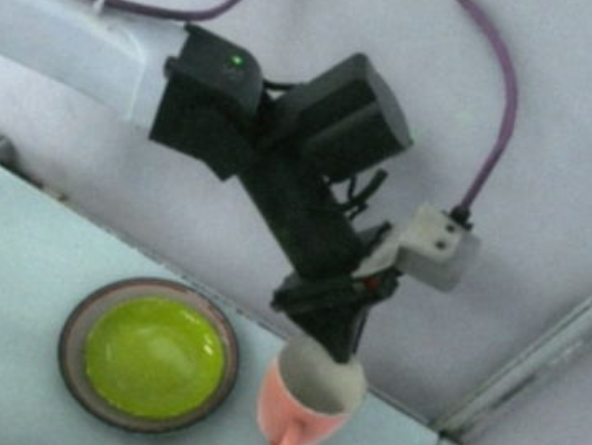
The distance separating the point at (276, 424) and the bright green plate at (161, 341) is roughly 18 cm.
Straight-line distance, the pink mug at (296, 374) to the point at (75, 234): 35 cm.
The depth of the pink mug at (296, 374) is 52 cm.
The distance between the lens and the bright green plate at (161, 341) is 57 cm.
